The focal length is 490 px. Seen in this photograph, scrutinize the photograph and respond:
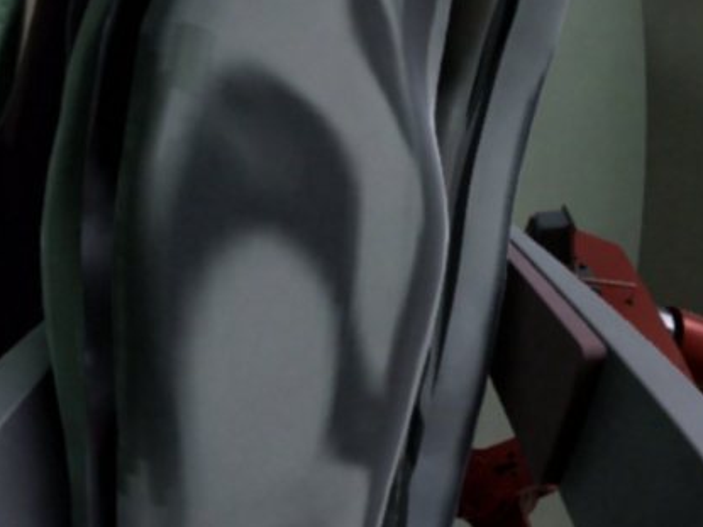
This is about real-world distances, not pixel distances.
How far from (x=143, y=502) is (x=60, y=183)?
0.068 feet

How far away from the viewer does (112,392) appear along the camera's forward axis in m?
0.031

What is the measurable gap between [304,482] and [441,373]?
3.4 cm

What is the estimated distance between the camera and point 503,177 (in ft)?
0.220

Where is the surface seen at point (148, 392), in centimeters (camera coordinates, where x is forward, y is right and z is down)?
(2.5, -1.1, 0.7)

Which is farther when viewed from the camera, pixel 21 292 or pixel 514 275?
pixel 21 292

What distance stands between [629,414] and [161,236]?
0.136ft

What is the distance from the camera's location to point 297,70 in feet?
0.100

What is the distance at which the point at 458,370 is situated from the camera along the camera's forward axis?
0.212 feet

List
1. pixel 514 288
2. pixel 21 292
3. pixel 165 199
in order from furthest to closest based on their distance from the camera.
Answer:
1. pixel 21 292
2. pixel 514 288
3. pixel 165 199

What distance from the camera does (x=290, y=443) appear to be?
3.2cm

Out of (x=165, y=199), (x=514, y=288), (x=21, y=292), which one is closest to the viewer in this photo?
(x=165, y=199)

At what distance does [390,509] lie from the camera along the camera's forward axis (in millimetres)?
65

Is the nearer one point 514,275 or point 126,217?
point 126,217

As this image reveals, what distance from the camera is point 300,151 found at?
3.1cm

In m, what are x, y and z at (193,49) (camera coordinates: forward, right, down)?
(0.025, -0.009, -0.012)

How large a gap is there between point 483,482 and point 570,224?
24.2 cm

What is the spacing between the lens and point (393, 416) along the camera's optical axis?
0.049 meters

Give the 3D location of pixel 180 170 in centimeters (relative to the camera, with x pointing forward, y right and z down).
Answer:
(2.5, -0.9, -0.5)

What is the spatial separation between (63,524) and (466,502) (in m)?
0.398

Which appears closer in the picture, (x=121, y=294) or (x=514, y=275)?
(x=121, y=294)

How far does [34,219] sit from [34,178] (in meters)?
0.013

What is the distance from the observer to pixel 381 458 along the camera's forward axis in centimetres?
4.9
